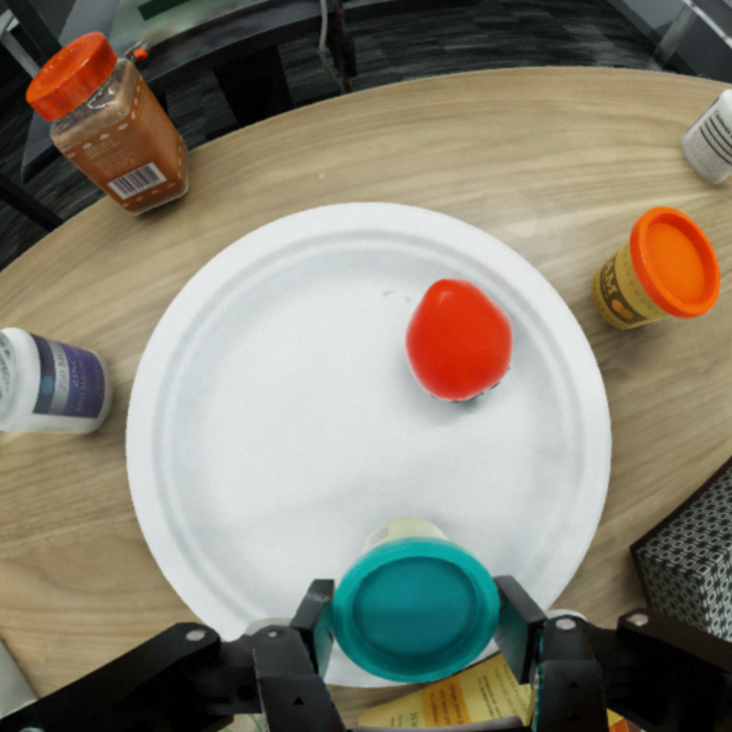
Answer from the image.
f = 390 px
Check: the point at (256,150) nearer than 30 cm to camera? Yes.
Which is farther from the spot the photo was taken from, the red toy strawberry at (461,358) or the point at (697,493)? The point at (697,493).
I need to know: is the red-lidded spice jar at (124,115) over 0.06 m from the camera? Yes.
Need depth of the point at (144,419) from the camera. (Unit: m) 0.154 m.
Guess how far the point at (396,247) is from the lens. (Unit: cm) 16.7 cm.
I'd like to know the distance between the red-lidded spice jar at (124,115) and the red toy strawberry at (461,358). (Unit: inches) 7.0 in.
